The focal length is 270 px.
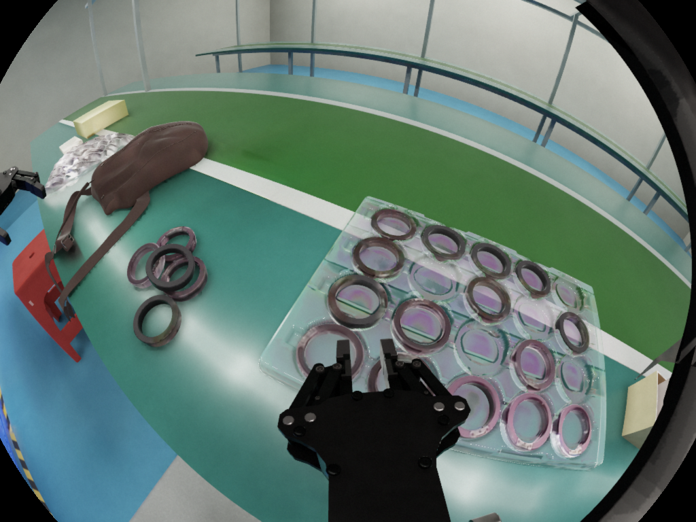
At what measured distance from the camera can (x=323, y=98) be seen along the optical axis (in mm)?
709

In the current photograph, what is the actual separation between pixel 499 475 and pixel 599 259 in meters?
0.43

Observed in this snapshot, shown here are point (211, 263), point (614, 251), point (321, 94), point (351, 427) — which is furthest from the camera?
point (321, 94)

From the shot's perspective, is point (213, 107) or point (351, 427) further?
point (213, 107)

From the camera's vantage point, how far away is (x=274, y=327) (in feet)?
0.78

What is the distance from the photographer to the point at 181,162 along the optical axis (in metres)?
0.39

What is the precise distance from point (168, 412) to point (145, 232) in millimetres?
255

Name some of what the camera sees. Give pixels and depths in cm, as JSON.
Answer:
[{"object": "pink ring", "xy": [490, 395], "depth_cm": 19.3}, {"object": "brown bag", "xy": [116, 192], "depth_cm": 32.4}, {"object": "dark grey ring", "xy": [177, 285], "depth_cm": 23.3}]

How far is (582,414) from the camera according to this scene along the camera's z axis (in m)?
0.17

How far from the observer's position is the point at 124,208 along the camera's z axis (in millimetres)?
331

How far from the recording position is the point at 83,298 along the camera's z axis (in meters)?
0.22

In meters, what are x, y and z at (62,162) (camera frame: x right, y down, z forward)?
(-0.797, -0.274, 0.405)

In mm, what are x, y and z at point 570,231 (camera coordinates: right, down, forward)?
(422, -56, 386)

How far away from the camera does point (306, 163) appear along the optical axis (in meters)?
0.43

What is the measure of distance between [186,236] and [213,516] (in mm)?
648

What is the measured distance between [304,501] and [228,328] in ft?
0.55

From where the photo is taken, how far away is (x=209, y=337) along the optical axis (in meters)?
0.22

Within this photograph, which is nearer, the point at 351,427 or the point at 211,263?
the point at 351,427
